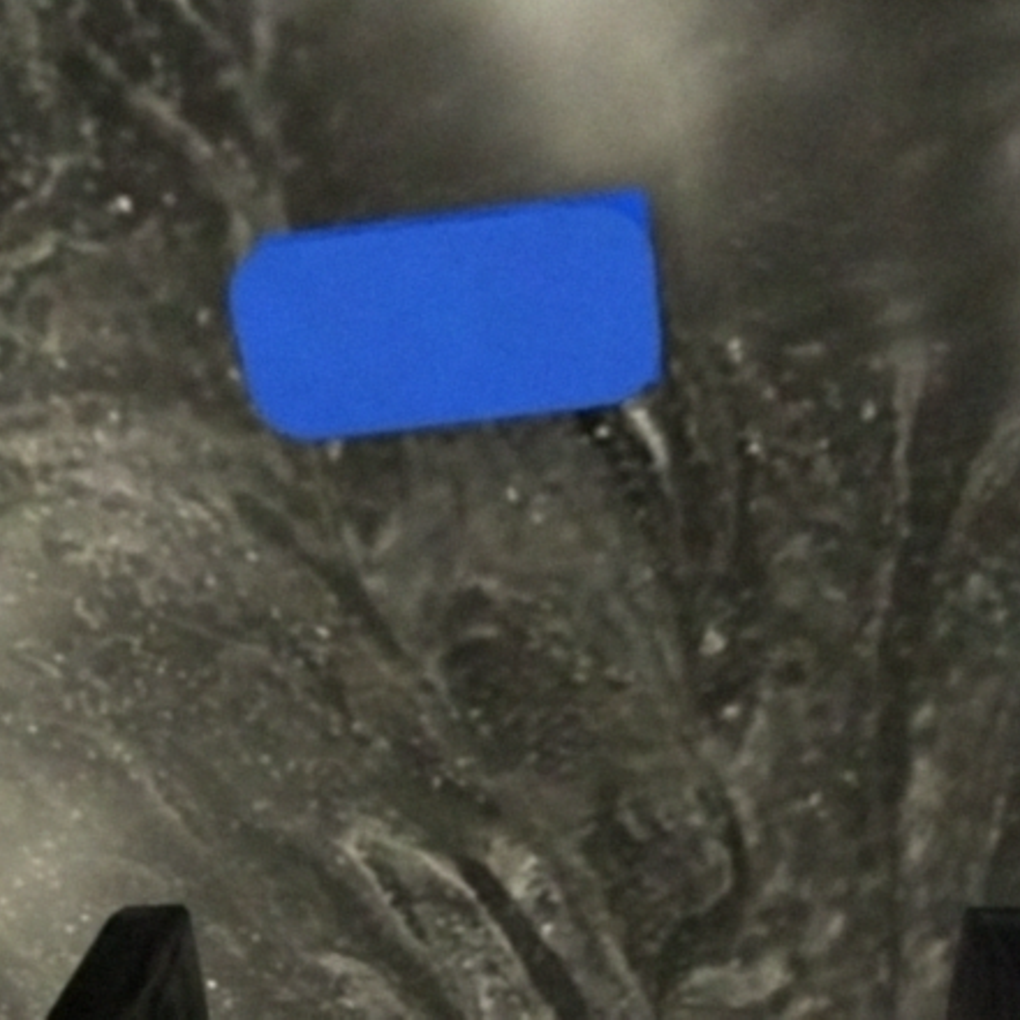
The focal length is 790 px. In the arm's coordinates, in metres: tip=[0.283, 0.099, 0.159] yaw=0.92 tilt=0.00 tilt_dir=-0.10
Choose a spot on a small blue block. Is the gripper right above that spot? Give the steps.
Small blue block: pixel (315, 373)
Going straight down, the gripper lands at: (567, 583)
Offset right in the picture ≈ -0.037 m
Offset up in the picture ≈ 0.060 m
Picture right, in the arm's axes = (cos(yaw), sin(yaw)) = (cos(0.92), sin(0.92)) = (0.606, 0.796)
Picture up, in the arm's axes = (-sin(yaw), cos(yaw)) = (-0.796, 0.606)
Move = offset right · picture right + offset up · picture up = -0.037 · (0.606, 0.796) + 0.060 · (-0.796, 0.606) = (-0.070, 0.007) m
Target = tip + move = (0.283, 0.099) + (-0.070, 0.007) = (0.213, 0.106) m
Distance to move = √((-0.070)² + 0.007²) = 0.070 m
Lined up (within 0.02 m)? 0.070 ≥ 0.02, so no
